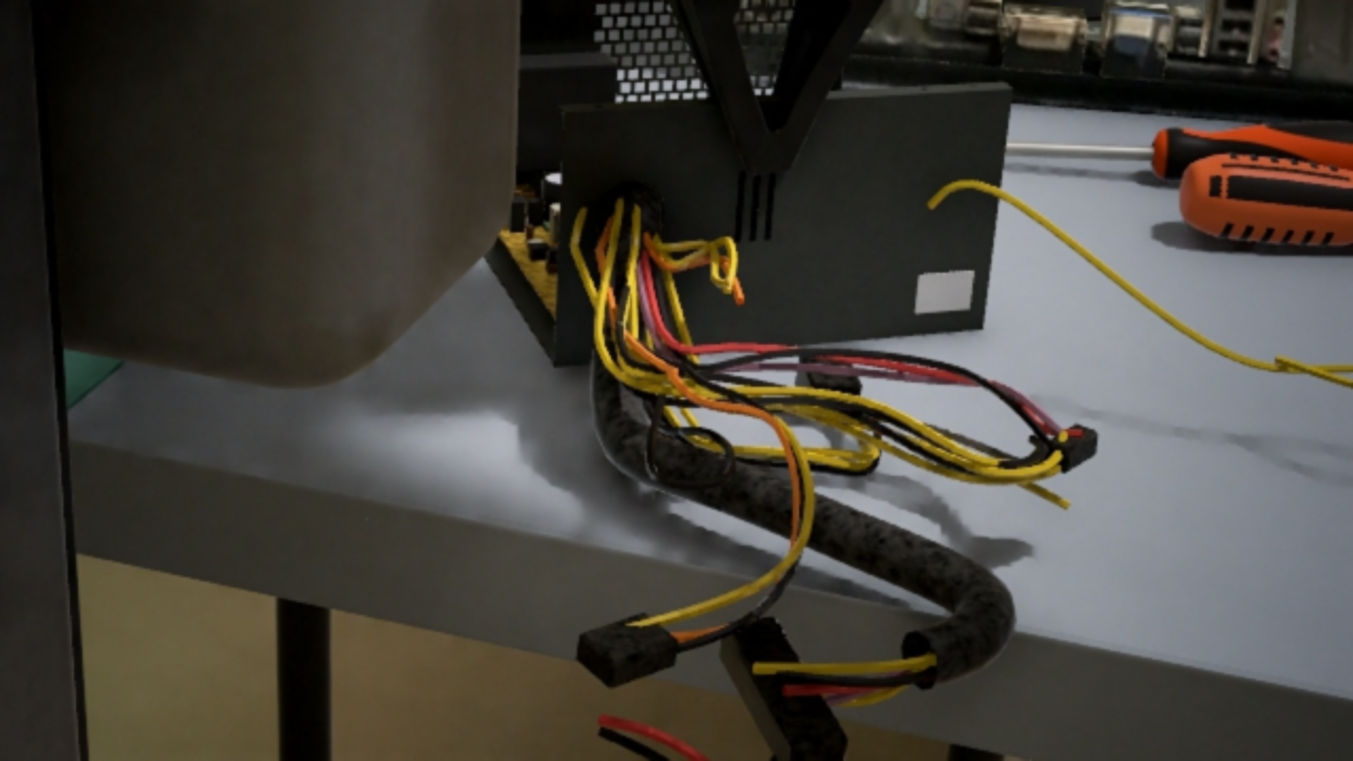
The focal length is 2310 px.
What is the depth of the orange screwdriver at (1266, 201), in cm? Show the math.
Actual size ~ 3.2 cm
Edges: (1263, 242), (1271, 156)
Apparent size = sqrt((1271 - 1263)**2 + (242 - 156)**2) = 86 px
Distance = focal length * actual size / apparent size = 2310 * 3.2 / 86 = 86.0 cm
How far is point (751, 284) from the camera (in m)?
0.733
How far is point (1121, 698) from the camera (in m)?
0.597
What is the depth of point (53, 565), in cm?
37.2
